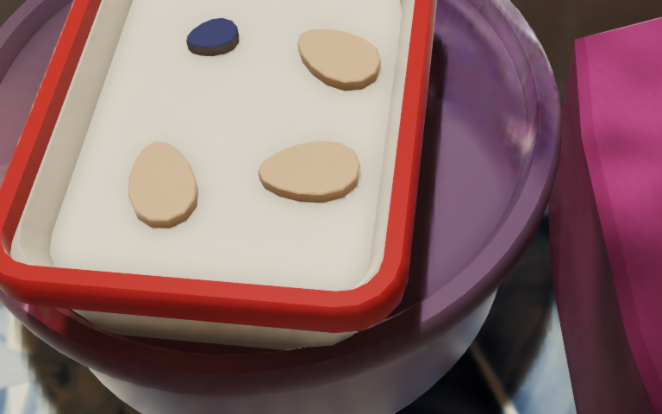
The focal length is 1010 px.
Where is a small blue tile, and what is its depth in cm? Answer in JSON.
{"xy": [225, 33], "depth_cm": 28.5}
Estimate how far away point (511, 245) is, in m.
0.268
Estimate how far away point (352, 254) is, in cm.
24.4
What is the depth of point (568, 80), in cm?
31.9
